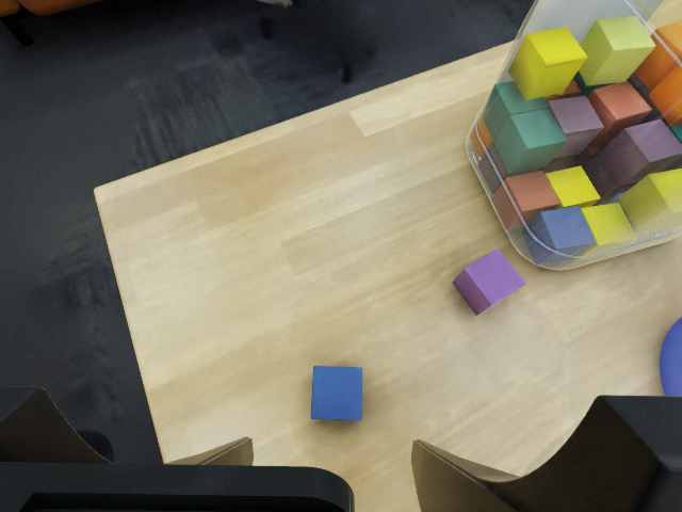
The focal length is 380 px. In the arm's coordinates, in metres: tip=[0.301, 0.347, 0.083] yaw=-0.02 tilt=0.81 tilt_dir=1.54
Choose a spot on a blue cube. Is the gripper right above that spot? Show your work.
Blue cube: at (340, 392)
Going straight down, the gripper lands at: (333, 438)
Offset right in the image ≈ 0.004 m
Offset up in the image ≈ 0.022 m
Image right, in the arm's axes = (cos(yaw), sin(yaw)) = (cos(-0.02), sin(-0.02)) = (1.000, -0.020)
Image up, in the arm's axes = (-sin(yaw), cos(yaw)) = (0.020, 1.000)
Move = offset right × image right + offset up × image up = 0.004 × (1.000, -0.020) + 0.022 × (0.020, 1.000) = (0.004, 0.022) m
Target = tip + move = (0.301, 0.347) + (0.004, 0.022) = (0.305, 0.369) m
Length of the move = √(0.004² + 0.022²) = 0.022 m
Lined up (within 0.02 m)? 0.022 ≥ 0.02, so no
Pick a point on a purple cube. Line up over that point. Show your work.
Purple cube: at (486, 277)
Going straight down, the gripper lands at: (333, 438)
Offset right in the image ≈ 0.085 m
Offset up in the image ≈ 0.084 m
Image right, in the arm's axes = (cos(yaw), sin(yaw)) = (cos(-0.02), sin(-0.02)) = (1.000, -0.020)
Image up, in the arm's axes = (-sin(yaw), cos(yaw)) = (0.020, 1.000)
Move = offset right × image right + offset up × image up = 0.085 × (1.000, -0.020) + 0.084 × (0.020, 1.000) = (0.087, 0.082) m
Target = tip + move = (0.301, 0.347) + (0.087, 0.082) = (0.388, 0.429) m
Length of the move = √(0.087² + 0.082²) = 0.120 m
Lined up before moving (within 0.02 m)? 0.120 ≥ 0.02, so no
